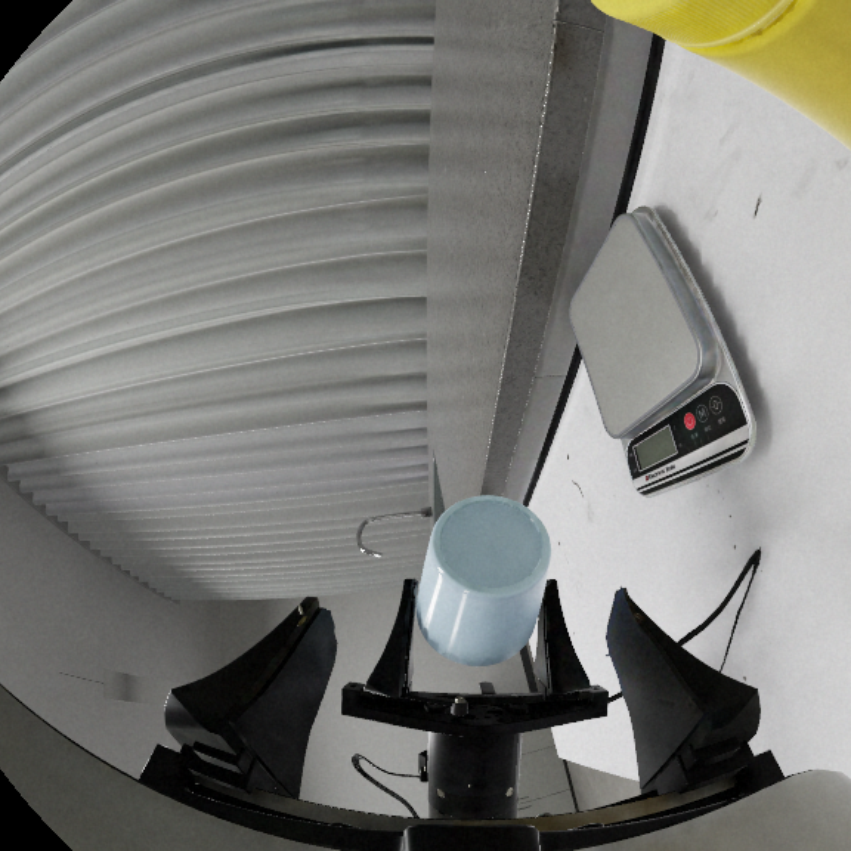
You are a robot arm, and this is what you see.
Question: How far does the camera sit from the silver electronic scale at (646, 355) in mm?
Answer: about 260 millimeters

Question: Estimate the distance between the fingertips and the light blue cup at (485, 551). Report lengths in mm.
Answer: about 43 millimeters

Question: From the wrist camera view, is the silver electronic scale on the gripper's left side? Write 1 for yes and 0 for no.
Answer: 0

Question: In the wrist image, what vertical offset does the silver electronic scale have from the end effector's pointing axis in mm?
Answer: up: 74 millimeters

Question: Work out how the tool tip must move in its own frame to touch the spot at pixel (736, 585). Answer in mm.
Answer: right: 173 millimeters, down: 54 millimeters and forward: 57 millimeters

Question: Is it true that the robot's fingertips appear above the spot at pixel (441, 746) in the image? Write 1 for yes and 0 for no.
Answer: 1

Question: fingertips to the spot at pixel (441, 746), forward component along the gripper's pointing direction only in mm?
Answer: about 6 millimeters

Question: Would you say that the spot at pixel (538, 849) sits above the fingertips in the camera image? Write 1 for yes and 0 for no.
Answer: 0

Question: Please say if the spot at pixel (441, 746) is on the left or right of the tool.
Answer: left

